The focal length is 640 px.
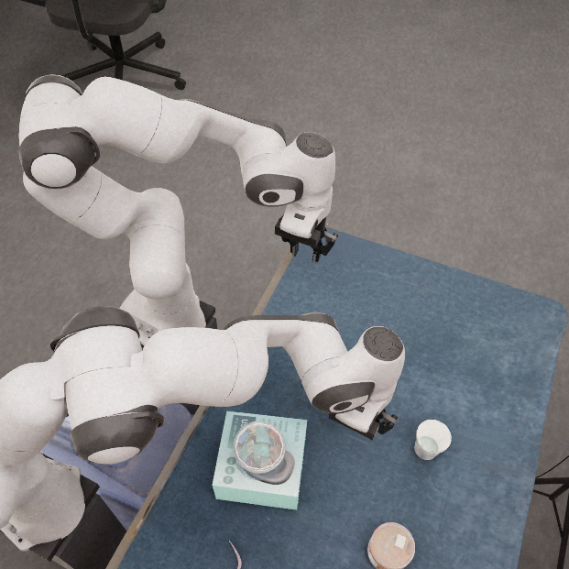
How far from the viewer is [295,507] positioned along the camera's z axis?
1.34 meters

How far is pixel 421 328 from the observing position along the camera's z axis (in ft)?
5.29

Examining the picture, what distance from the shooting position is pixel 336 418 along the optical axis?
1.16 meters

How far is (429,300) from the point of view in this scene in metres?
1.66

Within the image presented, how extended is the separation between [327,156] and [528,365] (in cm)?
77.5

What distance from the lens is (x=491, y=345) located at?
1.59 metres

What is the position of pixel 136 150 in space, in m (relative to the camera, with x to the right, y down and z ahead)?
(-0.248, -0.223, 1.065)

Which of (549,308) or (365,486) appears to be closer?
(365,486)

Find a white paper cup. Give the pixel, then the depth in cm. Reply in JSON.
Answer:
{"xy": [433, 444], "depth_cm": 142.9}

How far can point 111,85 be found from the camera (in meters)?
1.01

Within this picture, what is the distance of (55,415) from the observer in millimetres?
852

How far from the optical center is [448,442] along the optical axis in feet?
4.47

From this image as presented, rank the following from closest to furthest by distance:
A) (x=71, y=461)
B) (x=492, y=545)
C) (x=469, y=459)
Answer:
(x=492, y=545)
(x=469, y=459)
(x=71, y=461)

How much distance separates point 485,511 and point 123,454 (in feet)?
2.86

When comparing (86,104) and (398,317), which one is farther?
(398,317)

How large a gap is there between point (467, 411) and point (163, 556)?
74.6cm

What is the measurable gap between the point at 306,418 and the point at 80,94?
2.756ft

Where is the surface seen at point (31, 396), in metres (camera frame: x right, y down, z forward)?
(-0.332, 0.147, 0.834)
